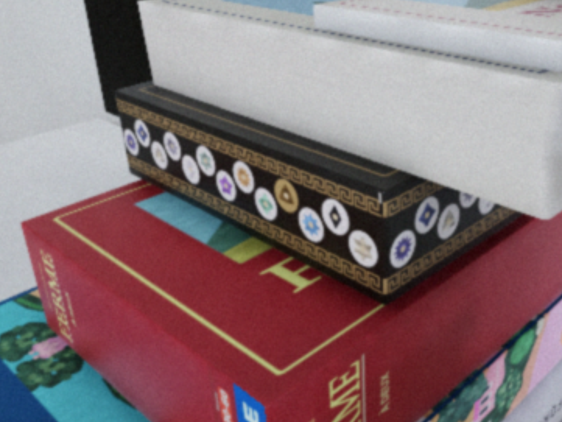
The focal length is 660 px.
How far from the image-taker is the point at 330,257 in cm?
26.7

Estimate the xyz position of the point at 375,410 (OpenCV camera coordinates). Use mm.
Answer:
(37, 77, 257)

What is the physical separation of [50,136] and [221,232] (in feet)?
2.98

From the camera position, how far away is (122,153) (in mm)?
1048

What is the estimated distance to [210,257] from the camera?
0.30m

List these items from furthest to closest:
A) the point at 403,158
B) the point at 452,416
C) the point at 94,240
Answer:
the point at 94,240, the point at 452,416, the point at 403,158

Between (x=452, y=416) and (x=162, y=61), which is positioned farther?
(x=162, y=61)

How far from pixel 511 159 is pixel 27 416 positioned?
241mm

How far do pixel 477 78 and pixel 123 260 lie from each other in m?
0.17

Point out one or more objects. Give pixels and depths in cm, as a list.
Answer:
- paperback (553, 27): 20.5 cm
- puzzle box (36, 397): 32.2 cm
- red game box (340, 390): 23.6 cm
- thick white book (279, 83): 28.1 cm
- black game box (382, 240): 24.0 cm

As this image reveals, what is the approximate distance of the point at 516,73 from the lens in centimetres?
19.2

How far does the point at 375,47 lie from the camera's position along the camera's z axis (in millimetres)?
231

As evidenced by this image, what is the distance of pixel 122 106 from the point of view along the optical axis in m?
0.36

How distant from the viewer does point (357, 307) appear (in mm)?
254

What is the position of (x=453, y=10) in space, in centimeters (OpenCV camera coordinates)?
(6.4, -7.5, 23.9)

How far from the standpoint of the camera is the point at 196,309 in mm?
262

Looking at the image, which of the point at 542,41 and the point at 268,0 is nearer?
the point at 542,41

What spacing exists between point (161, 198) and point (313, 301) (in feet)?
0.42
